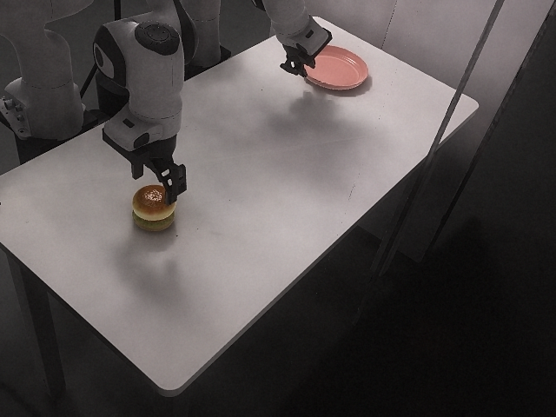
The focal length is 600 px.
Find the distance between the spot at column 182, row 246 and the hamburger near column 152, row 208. 93 mm
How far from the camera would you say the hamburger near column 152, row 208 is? 1147 mm
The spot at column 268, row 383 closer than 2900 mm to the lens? yes
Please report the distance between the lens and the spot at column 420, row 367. 1944 mm
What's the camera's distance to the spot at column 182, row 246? 1172 mm
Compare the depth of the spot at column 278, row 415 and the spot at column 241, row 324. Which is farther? the spot at column 278, row 415
